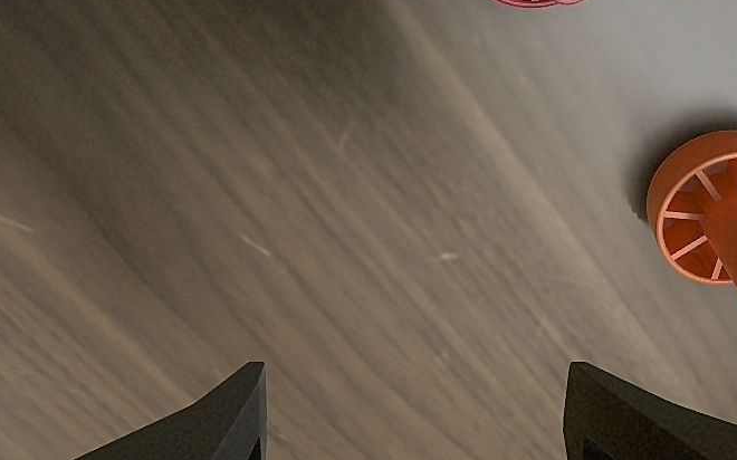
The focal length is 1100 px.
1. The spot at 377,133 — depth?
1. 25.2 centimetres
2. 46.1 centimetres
1
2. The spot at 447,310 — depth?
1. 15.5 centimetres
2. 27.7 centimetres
2
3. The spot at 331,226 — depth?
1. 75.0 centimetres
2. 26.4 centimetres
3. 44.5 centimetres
2
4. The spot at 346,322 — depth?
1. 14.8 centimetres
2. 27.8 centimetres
2
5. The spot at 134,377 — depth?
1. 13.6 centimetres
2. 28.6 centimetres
2
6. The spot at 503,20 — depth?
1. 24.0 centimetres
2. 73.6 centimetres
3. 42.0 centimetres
1
